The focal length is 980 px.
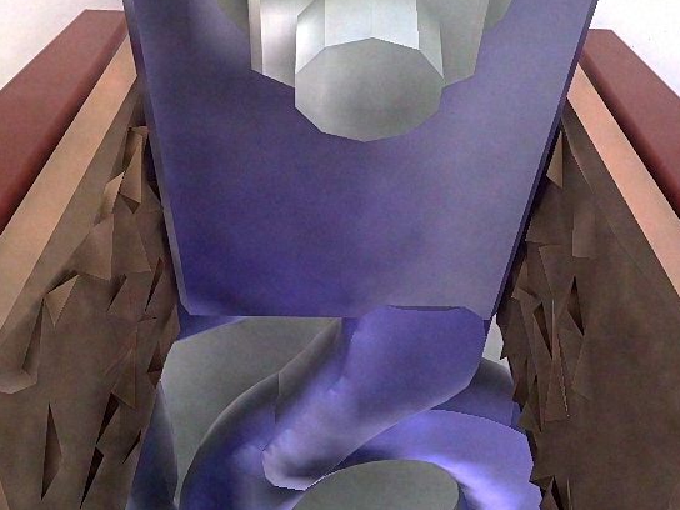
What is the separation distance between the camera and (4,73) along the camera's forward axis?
0.106 m

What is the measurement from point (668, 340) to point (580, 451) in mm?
14

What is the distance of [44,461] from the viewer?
0.039 m

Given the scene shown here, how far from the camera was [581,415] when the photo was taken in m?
0.050

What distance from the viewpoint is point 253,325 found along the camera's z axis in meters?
0.146

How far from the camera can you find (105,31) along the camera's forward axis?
6.0cm

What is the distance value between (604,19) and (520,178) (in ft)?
0.154

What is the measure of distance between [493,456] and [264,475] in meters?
0.022

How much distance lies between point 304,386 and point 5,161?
0.149 feet

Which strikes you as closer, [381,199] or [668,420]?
[668,420]

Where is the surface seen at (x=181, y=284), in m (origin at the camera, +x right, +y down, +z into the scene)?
(-0.011, 0.002, 0.067)

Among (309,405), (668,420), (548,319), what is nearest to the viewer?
(668,420)

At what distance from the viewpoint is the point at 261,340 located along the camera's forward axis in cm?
14.9

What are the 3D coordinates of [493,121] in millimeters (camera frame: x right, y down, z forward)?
(8, -7, 52)

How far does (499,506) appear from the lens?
0.333 ft

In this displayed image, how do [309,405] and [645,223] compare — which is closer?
[645,223]

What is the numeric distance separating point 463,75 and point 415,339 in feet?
0.104

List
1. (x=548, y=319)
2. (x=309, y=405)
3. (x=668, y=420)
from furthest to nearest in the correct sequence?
(x=309, y=405) > (x=548, y=319) > (x=668, y=420)

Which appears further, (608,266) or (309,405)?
(309,405)

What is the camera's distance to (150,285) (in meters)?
0.061

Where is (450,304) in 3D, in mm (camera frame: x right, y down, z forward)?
(8, 3, 69)

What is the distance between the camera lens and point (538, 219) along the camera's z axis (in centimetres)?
6.0

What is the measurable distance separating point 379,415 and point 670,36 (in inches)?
1.95
